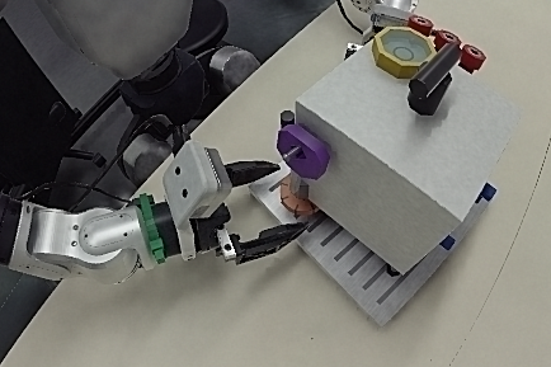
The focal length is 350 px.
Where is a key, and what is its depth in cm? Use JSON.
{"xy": [311, 163], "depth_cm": 24.1}
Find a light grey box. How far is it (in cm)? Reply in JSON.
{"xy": [381, 156], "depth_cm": 21.0}
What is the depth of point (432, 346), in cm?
30.6
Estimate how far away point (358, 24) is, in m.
0.514
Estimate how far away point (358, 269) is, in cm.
33.2
